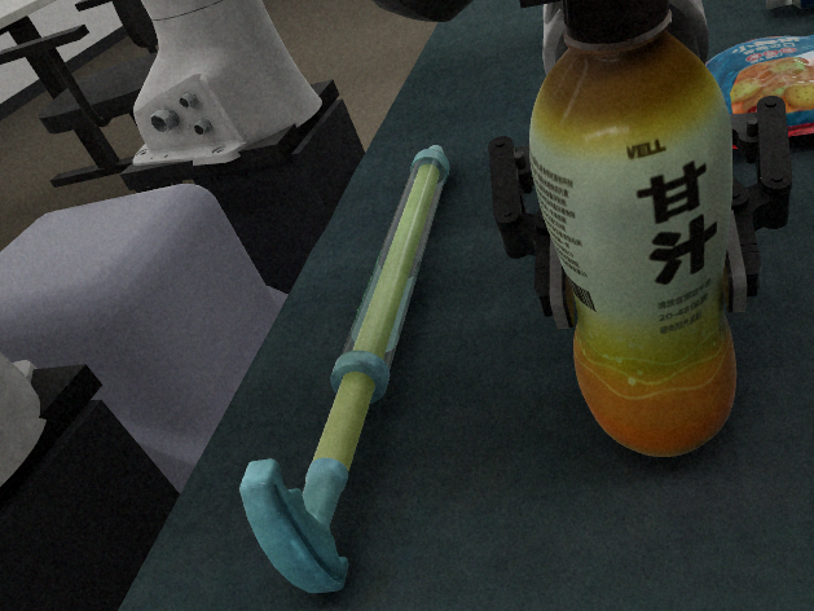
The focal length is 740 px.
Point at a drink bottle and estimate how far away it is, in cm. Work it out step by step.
Pixel: (643, 275)
Opposite edges: (557, 254), (729, 222)
Size in pixels = √((729 − 557)² + (254 − 222)²) = 175 px
Actual size ≈ 6.0 cm
Depth = focal length × actual size ÷ size in pixels = 740 × 6.0 ÷ 175 = 25.4 cm
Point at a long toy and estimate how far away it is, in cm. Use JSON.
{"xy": [287, 511], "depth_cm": 29.4}
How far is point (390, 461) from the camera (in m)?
0.384
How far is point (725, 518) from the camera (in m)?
0.307
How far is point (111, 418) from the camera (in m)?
0.514
